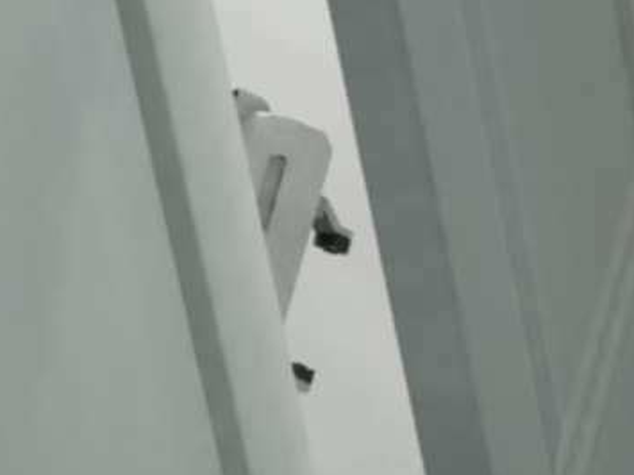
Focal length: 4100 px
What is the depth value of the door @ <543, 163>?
Looks like 225 centimeters.
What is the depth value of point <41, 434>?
Looks like 177 centimeters.
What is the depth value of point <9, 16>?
Looks like 176 centimeters.
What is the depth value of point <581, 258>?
Looks like 233 centimeters.
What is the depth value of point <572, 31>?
Looks like 238 centimeters.
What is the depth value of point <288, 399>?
Looks like 200 centimeters.
